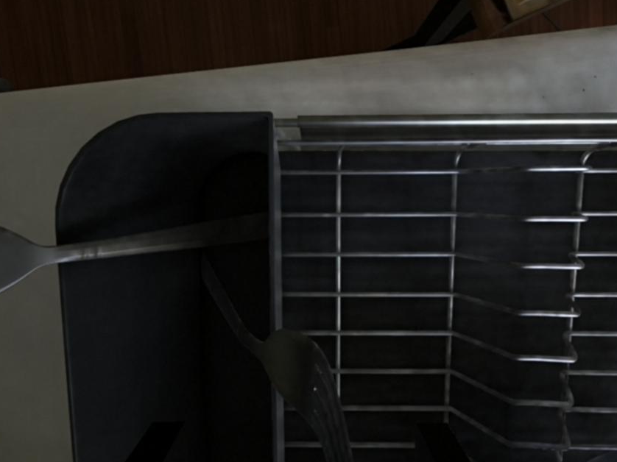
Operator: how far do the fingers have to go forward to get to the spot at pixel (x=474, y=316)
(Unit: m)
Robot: 0.170 meters.
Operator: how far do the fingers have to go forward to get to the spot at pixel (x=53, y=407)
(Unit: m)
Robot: 0.196 meters.
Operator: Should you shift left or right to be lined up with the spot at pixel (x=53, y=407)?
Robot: Left.
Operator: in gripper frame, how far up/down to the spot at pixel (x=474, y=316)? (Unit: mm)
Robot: Down: 51 millimeters.
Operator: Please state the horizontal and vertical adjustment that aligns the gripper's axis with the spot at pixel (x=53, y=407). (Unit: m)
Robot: Left: 0.243 meters / down: 0.153 meters.
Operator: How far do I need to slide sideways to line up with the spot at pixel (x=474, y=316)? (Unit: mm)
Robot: Right: 142 millimeters.
